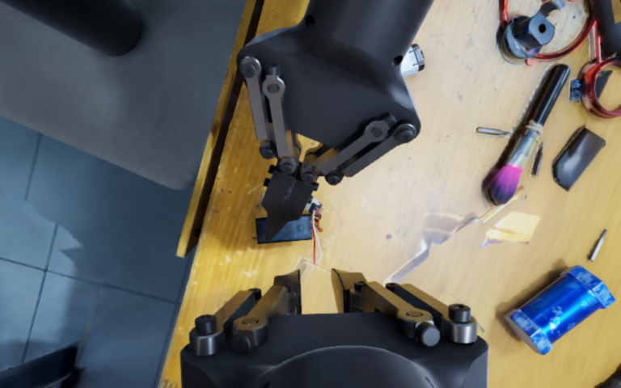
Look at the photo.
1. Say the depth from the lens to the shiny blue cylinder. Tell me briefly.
0.282m from the camera.
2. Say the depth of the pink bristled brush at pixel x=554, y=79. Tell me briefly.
0.279m from the camera.
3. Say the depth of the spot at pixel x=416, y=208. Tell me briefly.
0.295m from the camera.
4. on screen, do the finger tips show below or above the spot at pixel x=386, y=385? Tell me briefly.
In the image, the finger tips are above the spot at pixel x=386, y=385.
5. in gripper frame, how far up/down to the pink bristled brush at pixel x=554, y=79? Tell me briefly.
It's 0.129m up.
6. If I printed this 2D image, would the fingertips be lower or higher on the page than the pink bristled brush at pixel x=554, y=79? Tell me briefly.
In the 2D image, the fingertips appear lower than the pink bristled brush at pixel x=554, y=79.
